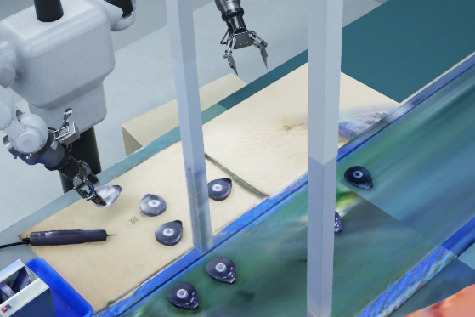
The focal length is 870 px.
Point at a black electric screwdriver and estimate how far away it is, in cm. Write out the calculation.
Position in the image: (57, 240)
Edge pixels: (29, 239), (113, 234)
Size in pixels = sqrt((113 - 29)^2 + (239 - 234)^2) = 84 px
Actual size ≈ 21.6 cm
Distance = focal length * actual size / size in pixels = 870 * 21.6 / 84 = 223.7 cm
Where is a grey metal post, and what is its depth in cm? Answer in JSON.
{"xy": [200, 201], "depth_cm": 208.4}
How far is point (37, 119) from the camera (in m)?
2.090
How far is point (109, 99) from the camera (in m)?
3.979
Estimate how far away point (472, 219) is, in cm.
220.9
